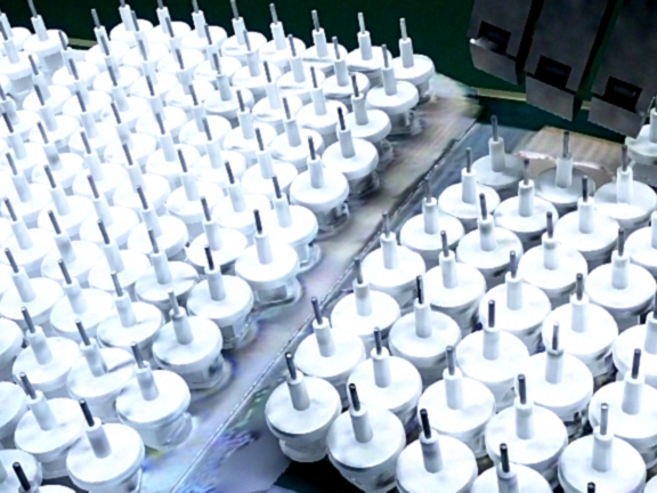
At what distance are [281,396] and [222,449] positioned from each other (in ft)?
0.15

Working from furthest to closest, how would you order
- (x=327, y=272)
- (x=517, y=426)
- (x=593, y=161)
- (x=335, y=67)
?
(x=335, y=67), (x=593, y=161), (x=327, y=272), (x=517, y=426)

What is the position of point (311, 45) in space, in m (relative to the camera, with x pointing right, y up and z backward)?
(-0.039, 0.480, -2.347)

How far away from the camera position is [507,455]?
0.39 metres

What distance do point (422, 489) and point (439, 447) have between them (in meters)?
0.02

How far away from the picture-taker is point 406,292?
0.52 meters

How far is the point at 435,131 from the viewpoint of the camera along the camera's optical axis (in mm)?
671

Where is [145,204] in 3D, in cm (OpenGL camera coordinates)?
(-10.6, 2.4, -57.1)

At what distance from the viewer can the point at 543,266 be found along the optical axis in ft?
1.68

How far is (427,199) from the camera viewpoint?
53.3 cm

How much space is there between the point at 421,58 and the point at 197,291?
0.26m

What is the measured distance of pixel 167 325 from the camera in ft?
1.71

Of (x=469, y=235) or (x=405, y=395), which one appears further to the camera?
(x=469, y=235)

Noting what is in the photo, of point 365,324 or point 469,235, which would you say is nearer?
point 365,324

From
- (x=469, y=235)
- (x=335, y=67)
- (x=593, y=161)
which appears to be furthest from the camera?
(x=335, y=67)

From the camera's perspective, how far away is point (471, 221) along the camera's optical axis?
55.2 centimetres

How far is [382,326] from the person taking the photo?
0.50 meters

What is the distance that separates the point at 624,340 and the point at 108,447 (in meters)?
0.25

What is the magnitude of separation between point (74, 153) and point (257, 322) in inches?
8.36

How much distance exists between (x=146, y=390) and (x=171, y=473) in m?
0.04

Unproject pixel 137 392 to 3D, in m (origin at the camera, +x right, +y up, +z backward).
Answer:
(-0.094, -0.072, -0.488)

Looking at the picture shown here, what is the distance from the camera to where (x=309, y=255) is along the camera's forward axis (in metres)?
0.59

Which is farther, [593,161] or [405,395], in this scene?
[593,161]
